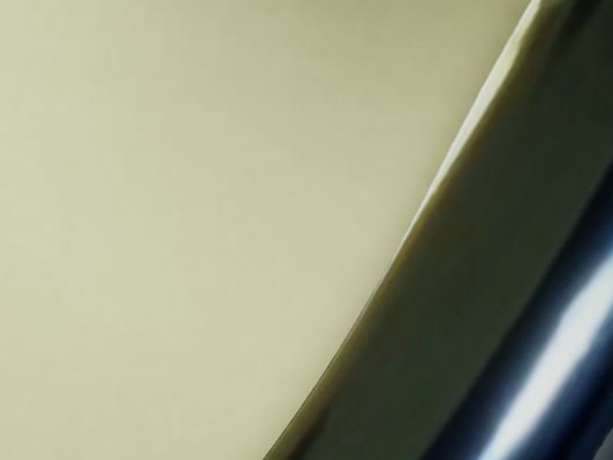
Estimate the distance between the camera and point x=471, y=261. I need it in cm.
about 24.3 cm
Check whether the distance from the camera to point x=532, y=211 is below 46 cm. Answer yes or no.
yes
how far away is point x=458, y=261 from the camera in this shot
I need it in cm.
about 24.5 cm
